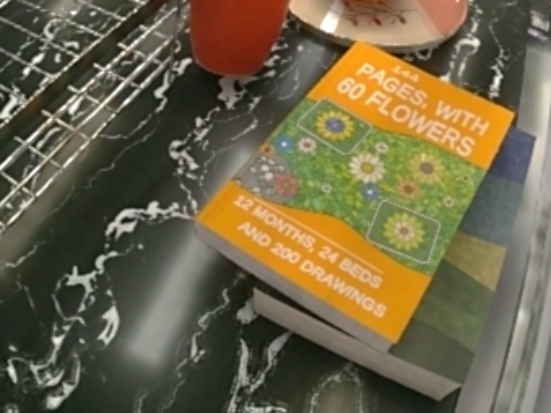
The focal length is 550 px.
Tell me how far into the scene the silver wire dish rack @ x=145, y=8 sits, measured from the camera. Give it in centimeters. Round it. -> Its depth is about 33 centimetres.
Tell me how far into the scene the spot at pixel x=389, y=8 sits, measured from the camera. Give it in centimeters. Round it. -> Its depth is about 51 centimetres.
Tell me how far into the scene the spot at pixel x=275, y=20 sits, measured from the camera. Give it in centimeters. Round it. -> Its depth is about 40 centimetres.
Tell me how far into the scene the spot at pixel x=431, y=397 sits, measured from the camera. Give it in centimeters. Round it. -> Its depth is about 31 centimetres.
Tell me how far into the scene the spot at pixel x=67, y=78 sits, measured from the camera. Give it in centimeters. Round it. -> Its depth is about 29 centimetres.
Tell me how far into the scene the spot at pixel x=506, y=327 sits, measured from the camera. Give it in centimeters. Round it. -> Its depth is about 37 centimetres.
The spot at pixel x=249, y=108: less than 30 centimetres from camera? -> No.
